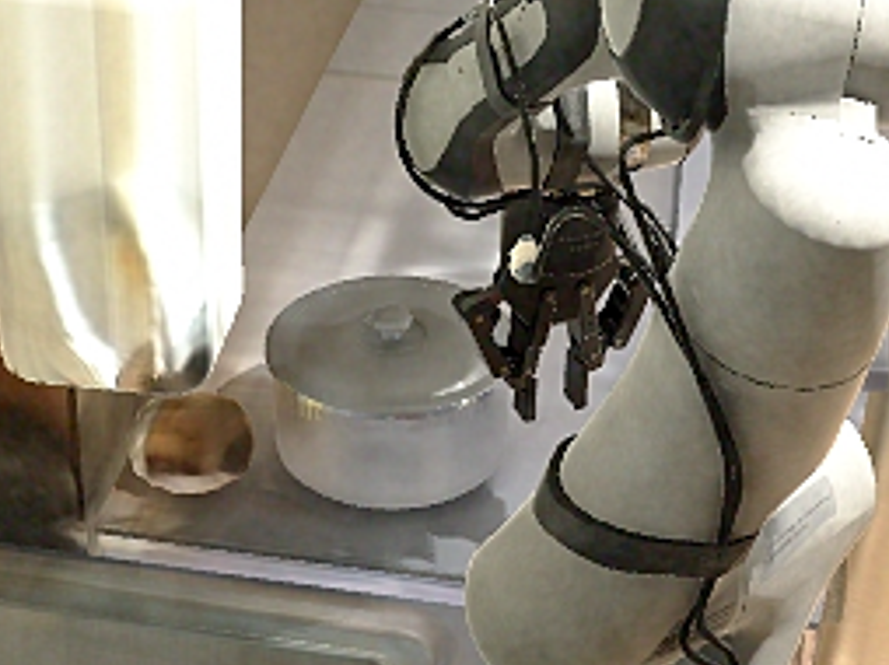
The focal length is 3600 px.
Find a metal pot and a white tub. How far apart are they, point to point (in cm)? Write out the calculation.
Metal pot: at (355, 456), depth ≈ 247.6 cm
White tub: at (82, 138), depth ≈ 219.6 cm
Offset in the image plane ≈ 26.2 cm
Depth offset = 247.6 - 219.6 = 28.0 cm
Straight-line distance = sqrt(offset in the image plane^2 + depth offset^2) = sqrt(26.2^2 + 28.0^2) = 38.3 cm
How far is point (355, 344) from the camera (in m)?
2.501
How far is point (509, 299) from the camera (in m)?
2.285
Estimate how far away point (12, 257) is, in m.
2.255
